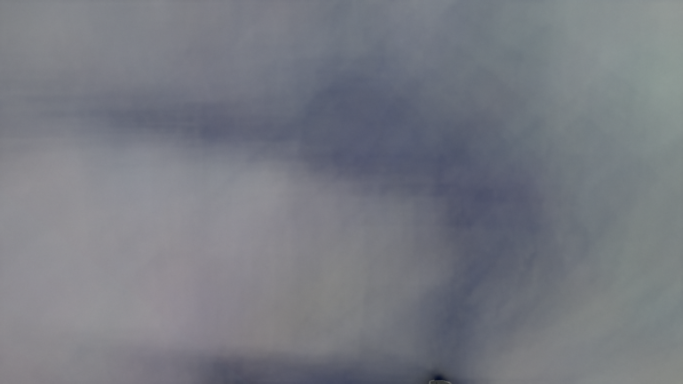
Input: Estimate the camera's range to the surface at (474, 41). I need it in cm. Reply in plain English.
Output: The camera sees the surface at (474, 41) at a depth of 7.3 cm.
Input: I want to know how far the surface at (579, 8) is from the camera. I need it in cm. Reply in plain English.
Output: In this image, the depth of the surface at (579, 8) is roughly 7.2 cm.
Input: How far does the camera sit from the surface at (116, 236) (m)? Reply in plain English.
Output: The surface at (116, 236) has a depth from the camera of 0.081 m.
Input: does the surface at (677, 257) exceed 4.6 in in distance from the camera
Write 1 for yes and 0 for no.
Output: 0
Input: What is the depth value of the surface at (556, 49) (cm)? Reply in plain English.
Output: The surface at (556, 49) lies at roughly 7.4 cm from the camera.
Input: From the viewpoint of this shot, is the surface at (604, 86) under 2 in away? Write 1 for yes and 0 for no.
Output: 0
